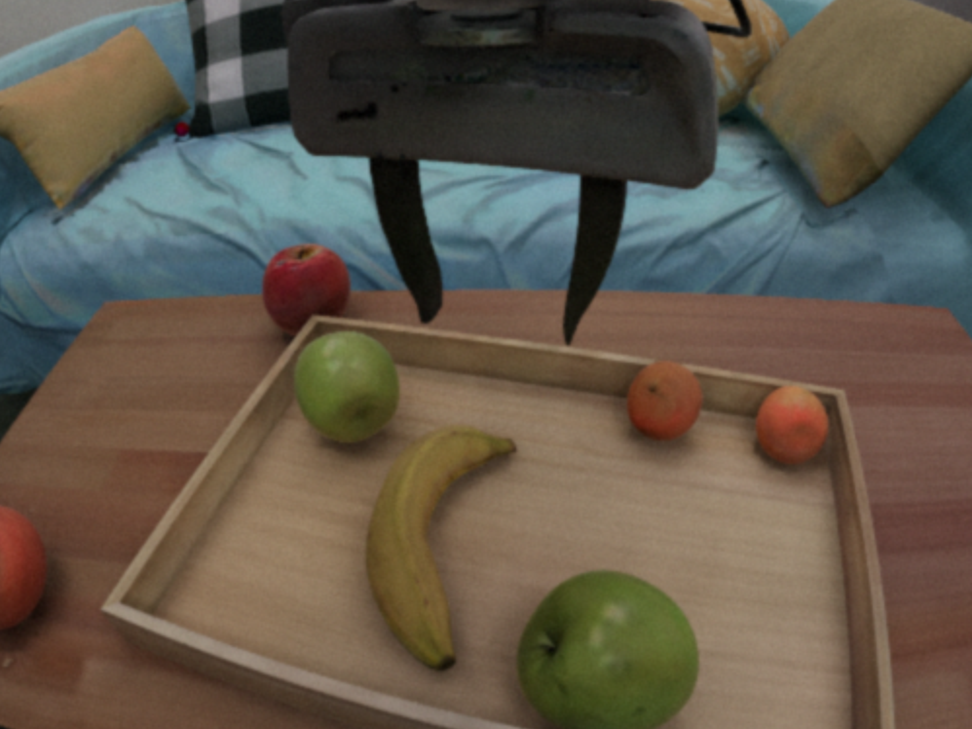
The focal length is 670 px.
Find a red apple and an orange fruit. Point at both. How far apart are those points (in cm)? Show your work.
Red apple: pixel (322, 273), depth ≈ 52.6 cm
Orange fruit: pixel (663, 402), depth ≈ 41.5 cm
Offset across the image ≈ 25.8 cm
Depth offset = 52.6 - 41.5 = 11.1 cm
Straight-line distance = √(offset across the image² + depth offset²) = √(25.8² + 11.1²) = 28.1 cm
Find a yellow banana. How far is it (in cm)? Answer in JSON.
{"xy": [411, 486], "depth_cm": 38.2}
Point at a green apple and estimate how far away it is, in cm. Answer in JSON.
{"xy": [624, 665], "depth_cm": 24.5}
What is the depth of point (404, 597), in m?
0.33
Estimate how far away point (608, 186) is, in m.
0.27
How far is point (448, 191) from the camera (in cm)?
82.4
